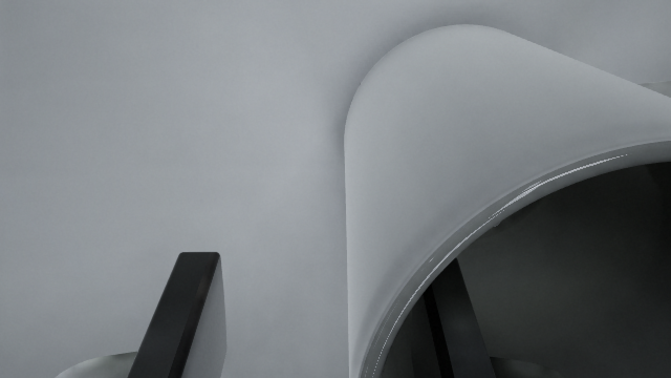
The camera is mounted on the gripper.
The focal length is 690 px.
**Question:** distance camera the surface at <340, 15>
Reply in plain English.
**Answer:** Depth: 0.204 m.

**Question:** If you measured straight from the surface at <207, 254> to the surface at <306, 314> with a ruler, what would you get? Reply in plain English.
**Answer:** Estimated: 0.134 m.

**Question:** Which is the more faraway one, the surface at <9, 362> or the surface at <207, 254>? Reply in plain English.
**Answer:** It's the surface at <9, 362>.

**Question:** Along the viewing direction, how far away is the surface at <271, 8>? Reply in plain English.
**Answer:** 0.202 m from the camera.

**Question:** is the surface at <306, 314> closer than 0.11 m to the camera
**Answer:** No

